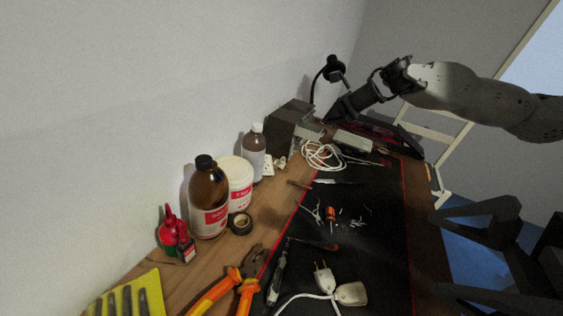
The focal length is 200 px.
### Is the brown bottle at (207,203) or is the spot at pixel (397,88) the farther one from the camera?
The spot at pixel (397,88).

### How far is the parts cabinet at (295,115) located from the white extension cord at (353,294)?
About 51.7 centimetres.

### Depth reading at the white extension cord at (353,294)?
About 37.9 centimetres.

### Looking at this photo, what's the depth of the plastic parts box at (365,149)?
About 79.2 centimetres.

